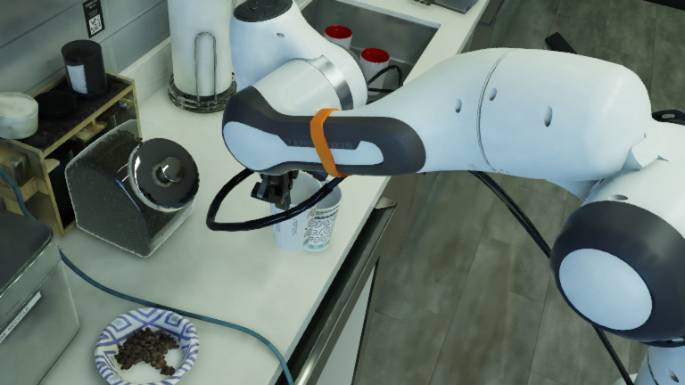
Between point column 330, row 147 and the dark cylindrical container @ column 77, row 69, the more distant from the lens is the dark cylindrical container @ column 77, row 69.
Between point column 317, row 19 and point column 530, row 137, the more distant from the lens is point column 317, row 19.
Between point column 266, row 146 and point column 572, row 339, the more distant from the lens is point column 572, row 339.
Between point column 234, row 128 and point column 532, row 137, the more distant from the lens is point column 234, row 128.
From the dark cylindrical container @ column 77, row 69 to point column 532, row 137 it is 0.911 metres.
